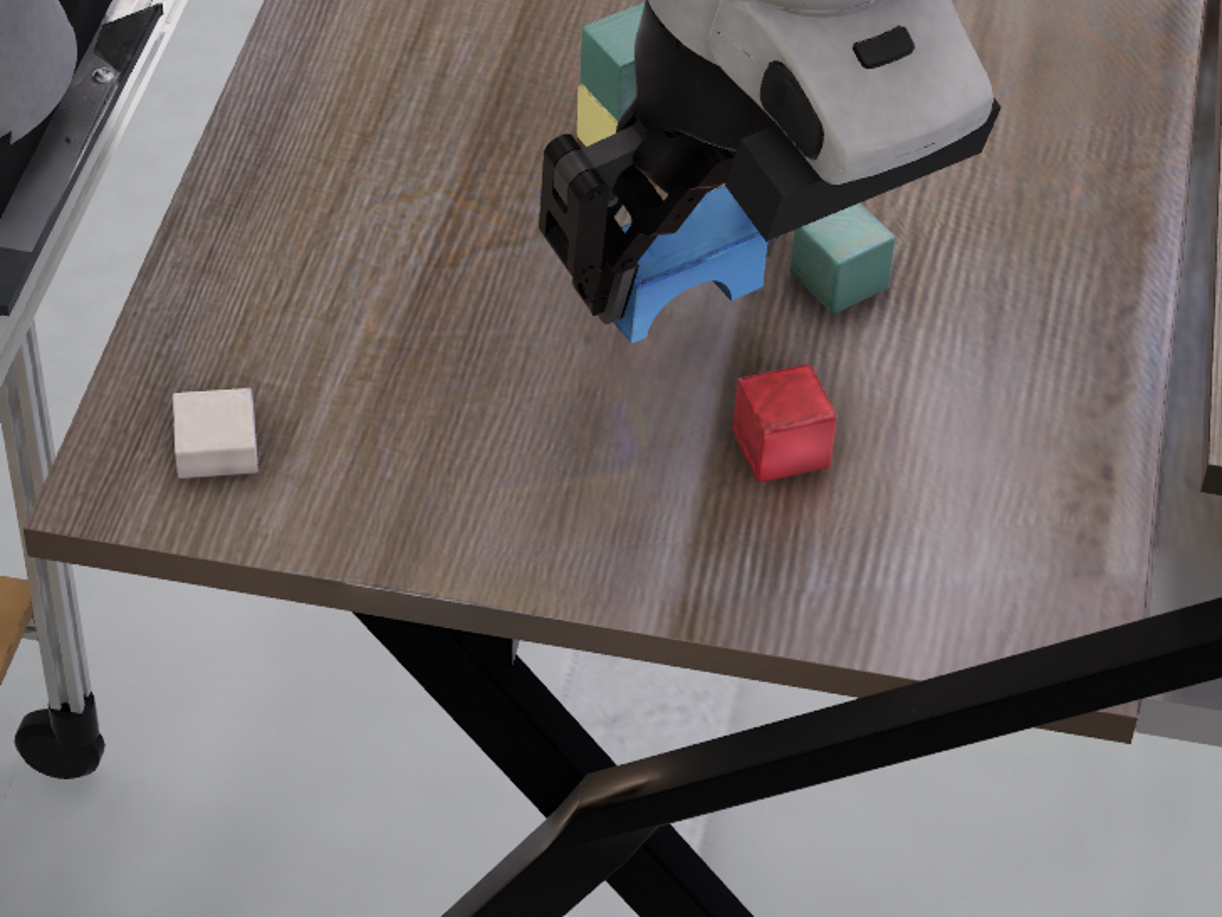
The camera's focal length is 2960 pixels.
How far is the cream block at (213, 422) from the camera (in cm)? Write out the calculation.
Physical span ~ 3.3 cm
Edge pixels: (211, 391), (217, 475)
Apparent span = sqrt((217 - 211)**2 + (475 - 391)**2) = 84 px
Depth = focal length * physical span / apparent span = 2960 * 3.3 / 84 = 116.3 cm
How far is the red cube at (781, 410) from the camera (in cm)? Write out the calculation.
Physical span ~ 4.0 cm
Edge pixels: (773, 371), (795, 474)
Apparent span = sqrt((795 - 773)**2 + (474 - 371)**2) = 105 px
Depth = focal length * physical span / apparent span = 2960 * 4.0 / 105 = 112.8 cm
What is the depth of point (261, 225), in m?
1.181
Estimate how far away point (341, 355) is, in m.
1.136
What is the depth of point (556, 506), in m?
1.092
